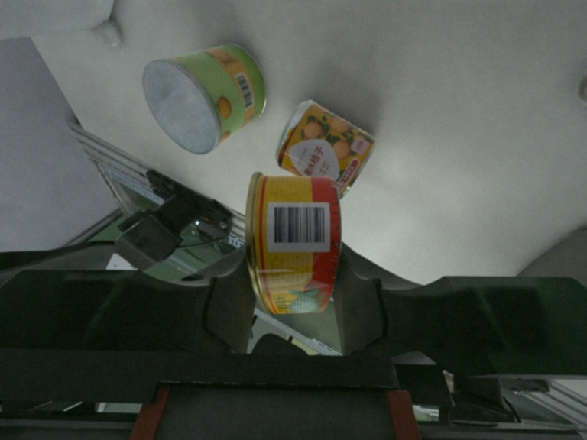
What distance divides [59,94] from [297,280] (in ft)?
2.103

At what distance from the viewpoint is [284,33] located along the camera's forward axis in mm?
188

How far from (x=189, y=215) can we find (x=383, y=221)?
1.143ft

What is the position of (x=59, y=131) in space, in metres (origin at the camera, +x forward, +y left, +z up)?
(0.463, 0.500, 0.191)

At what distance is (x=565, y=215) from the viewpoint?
0.622ft

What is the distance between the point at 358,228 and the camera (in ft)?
0.999

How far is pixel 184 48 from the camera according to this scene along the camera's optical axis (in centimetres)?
23.6

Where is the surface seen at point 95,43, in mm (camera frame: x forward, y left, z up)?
(285, 261, 232)

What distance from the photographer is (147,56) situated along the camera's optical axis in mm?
263

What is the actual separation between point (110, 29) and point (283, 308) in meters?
0.356

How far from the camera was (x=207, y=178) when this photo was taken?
1.239ft

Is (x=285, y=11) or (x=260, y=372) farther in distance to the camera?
(x=285, y=11)

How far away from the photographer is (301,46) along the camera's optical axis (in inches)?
7.43

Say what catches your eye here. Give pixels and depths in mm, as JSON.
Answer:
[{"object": "small peach can", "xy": [245, 105], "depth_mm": 205}]

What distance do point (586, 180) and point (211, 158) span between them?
0.400 metres

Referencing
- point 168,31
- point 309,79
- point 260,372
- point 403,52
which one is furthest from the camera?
point 168,31

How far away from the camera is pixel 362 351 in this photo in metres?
0.082
